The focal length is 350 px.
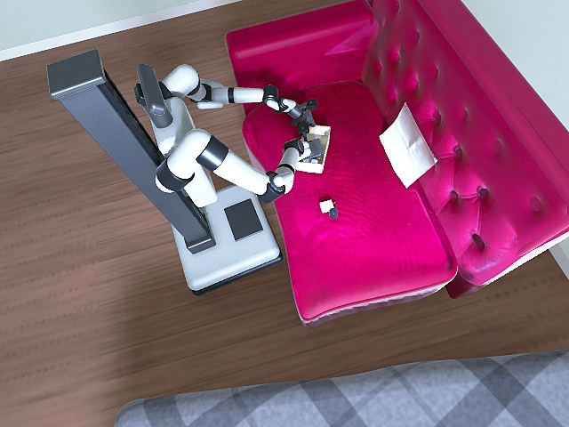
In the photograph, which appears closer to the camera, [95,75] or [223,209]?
[95,75]

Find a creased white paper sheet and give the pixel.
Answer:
(416, 157)

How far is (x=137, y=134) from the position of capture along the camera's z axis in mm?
1008

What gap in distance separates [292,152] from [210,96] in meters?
0.445

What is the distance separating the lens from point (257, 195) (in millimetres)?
1090

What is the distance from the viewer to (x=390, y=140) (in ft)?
5.056

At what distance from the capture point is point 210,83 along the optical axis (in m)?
1.419

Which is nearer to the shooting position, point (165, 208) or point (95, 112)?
point (95, 112)

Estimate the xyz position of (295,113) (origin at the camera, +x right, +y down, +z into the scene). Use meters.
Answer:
(0.048, -0.433, 1.508)

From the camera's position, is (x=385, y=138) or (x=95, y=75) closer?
(x=95, y=75)

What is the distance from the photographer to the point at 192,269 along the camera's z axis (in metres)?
1.673

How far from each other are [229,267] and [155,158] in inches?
28.20

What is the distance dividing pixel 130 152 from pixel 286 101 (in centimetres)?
68.0

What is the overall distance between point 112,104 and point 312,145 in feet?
2.506

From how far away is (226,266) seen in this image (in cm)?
166.7

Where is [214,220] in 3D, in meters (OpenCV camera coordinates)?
(-0.357, 0.034, 1.782)

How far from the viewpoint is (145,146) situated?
3.464 ft

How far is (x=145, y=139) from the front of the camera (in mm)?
1047
